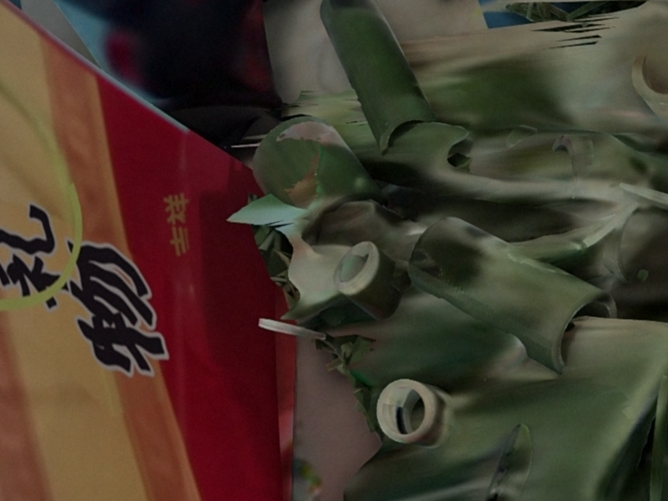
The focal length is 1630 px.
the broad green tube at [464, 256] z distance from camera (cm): 54
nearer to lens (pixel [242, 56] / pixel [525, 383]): pixel [525, 383]
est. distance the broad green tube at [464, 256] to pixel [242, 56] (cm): 18
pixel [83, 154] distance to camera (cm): 59
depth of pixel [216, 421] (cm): 59
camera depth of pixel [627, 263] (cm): 52
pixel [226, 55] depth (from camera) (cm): 68
